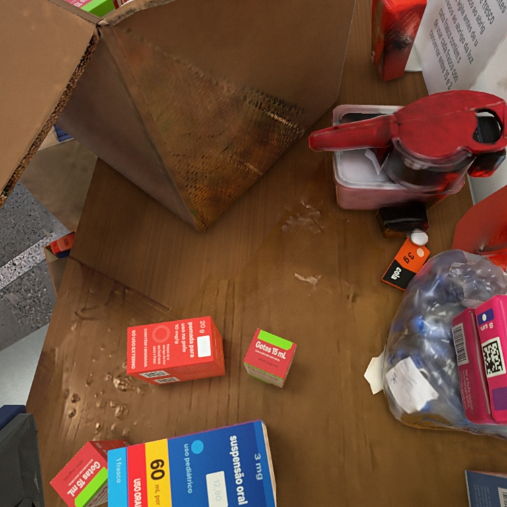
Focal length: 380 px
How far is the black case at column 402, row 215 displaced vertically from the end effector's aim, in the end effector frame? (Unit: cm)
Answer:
1.4 cm up
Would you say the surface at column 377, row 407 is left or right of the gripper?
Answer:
right
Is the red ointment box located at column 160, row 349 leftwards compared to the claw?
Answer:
yes
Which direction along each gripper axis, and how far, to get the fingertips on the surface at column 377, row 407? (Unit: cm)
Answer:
11.1 cm right, then 18.2 cm down, then 31.2 cm forward
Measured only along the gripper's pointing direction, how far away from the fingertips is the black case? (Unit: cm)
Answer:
41.8 cm
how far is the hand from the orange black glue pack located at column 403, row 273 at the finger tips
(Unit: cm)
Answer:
42.4 cm
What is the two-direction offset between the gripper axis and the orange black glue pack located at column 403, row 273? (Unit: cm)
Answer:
15.6 cm right, then 5.4 cm down
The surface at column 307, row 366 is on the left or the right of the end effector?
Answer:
right
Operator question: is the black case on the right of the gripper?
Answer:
yes
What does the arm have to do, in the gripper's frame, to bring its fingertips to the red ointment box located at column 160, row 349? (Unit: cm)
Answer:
10.3 cm left, then 9.5 cm down, then 26.5 cm forward
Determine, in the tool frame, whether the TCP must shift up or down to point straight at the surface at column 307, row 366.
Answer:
down
